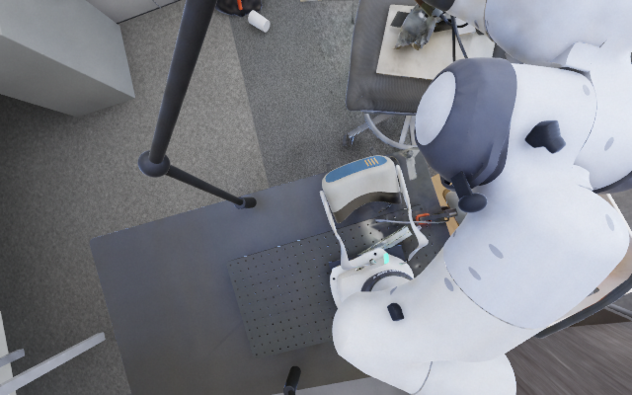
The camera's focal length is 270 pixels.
* **less depth (the point at (x=575, y=221) vs the white cylinder at (x=260, y=21)):** the point at (x=575, y=221)
* **the point at (x=446, y=186) camera depth:** 26.4 cm
* **the clamp at (x=453, y=213) distance from viewpoint:** 69.6 cm
